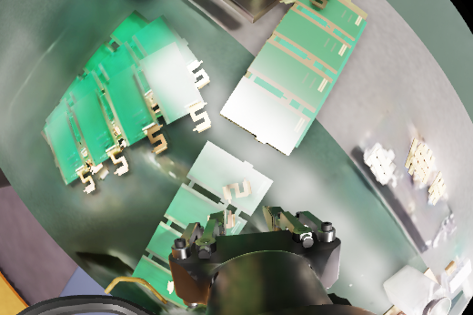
Operator: how about the green circuit board panel at [217, 172], up or down from the gripper's centerline in the gripper cam? Reply in plain English.
Robot: Up in the wrist-cam view.
Operator: how about pixel [170, 107], up or down from the gripper's centerline in the gripper cam? Reply in plain English.
Robot: Up in the wrist-cam view.
Operator: how about pixel [417, 34], up or down from the gripper's centerline in the gripper cam? Reply in plain English.
Robot: Up in the wrist-cam view.
Operator: how far do I still have to push forward to be even with the green circuit board panel at [217, 172]
Reply in plain English.
Robot: 16 mm along the approach axis.
Operator: Which way to the green circuit board panel at [217, 172] from the tool tip, left or right? Reply in plain English.
Robot: Left for the green circuit board panel at [217, 172].
